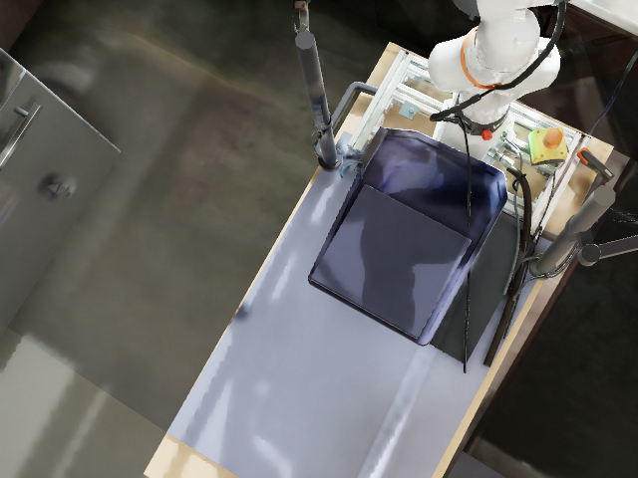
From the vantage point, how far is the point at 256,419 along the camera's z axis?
199.2cm

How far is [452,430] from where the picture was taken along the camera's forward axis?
76.52 inches

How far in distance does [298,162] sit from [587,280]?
102.1 centimetres

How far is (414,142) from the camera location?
6.207 ft

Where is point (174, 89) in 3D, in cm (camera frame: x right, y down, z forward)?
(-50.7, -52.8, 301.7)

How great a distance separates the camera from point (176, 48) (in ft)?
9.994

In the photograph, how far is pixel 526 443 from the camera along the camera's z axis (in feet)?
8.701

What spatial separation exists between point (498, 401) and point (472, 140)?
3.527ft

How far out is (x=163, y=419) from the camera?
9.166 feet

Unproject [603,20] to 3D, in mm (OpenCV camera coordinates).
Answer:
(683, -525, 2057)

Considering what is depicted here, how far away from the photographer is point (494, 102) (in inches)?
70.01

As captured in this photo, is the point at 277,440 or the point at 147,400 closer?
the point at 277,440

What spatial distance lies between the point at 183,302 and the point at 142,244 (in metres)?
0.251

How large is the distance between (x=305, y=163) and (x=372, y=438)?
1201 millimetres

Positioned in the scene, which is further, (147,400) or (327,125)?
(147,400)

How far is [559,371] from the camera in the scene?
268.3 cm

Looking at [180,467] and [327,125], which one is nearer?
[327,125]
